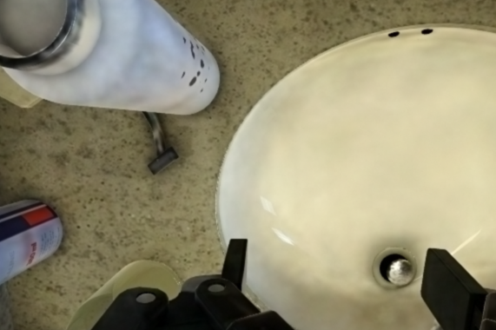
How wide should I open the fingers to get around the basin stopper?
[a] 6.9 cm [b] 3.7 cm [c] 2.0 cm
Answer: b
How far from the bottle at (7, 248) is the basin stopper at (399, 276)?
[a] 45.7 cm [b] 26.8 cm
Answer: a
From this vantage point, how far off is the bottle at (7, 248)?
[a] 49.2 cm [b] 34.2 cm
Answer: b
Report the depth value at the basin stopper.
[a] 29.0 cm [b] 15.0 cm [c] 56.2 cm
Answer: c
